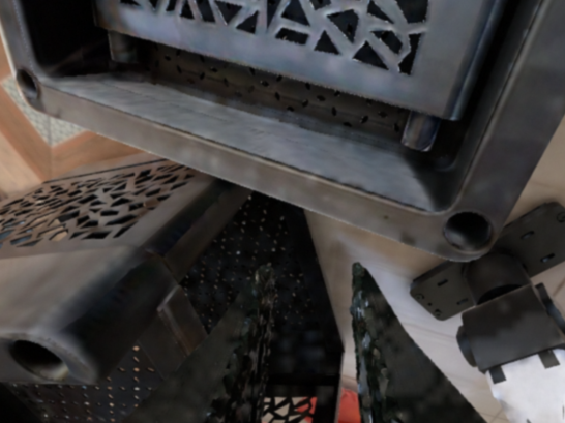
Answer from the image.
To grasp the black patterned plastic panel at pixel (457, 21), the jaws have to slide right.
In the pointing direction, the distance still to close between the jaws and the spot at (121, 399) is 3.6 centimetres.
From the fingertips, the distance to the spot at (24, 58) comes to 28.1 centimetres.
